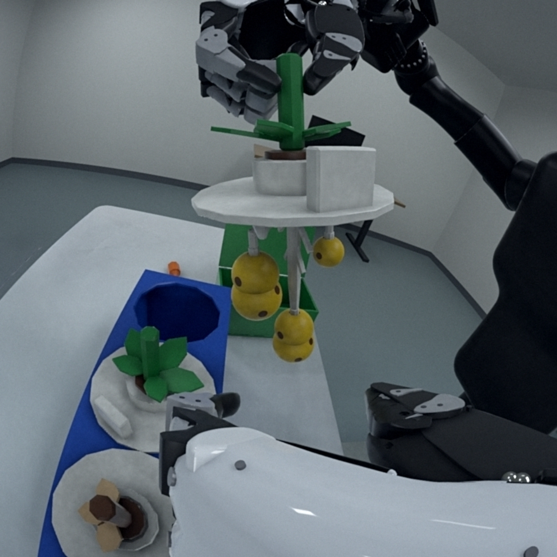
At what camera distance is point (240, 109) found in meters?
0.176

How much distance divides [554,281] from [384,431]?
32.7cm

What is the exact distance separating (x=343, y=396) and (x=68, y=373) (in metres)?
1.298

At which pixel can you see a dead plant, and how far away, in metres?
[121,516], 0.078 metres

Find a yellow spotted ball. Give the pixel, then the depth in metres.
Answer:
(328,252), 0.160 metres

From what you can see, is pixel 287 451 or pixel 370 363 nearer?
pixel 287 451

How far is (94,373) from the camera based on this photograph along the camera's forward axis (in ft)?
0.609

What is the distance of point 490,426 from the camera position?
0.061 m

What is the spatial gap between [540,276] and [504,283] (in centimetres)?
6.6

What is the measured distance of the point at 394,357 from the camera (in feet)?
5.545

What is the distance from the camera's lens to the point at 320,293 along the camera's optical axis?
205.4 cm

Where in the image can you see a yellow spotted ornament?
(299,347)

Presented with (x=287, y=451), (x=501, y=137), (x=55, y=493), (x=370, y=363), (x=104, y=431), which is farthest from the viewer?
(x=370, y=363)

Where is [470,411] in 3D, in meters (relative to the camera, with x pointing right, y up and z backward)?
(0.069, -0.048, -0.075)

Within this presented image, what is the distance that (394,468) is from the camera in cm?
6.2

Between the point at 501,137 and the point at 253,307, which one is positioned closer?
the point at 253,307

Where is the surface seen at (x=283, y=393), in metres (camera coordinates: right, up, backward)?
(0.007, -0.170, -0.386)

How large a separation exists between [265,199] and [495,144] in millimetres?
453

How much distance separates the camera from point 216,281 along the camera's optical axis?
478 mm

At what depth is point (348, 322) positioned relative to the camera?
6.111 feet
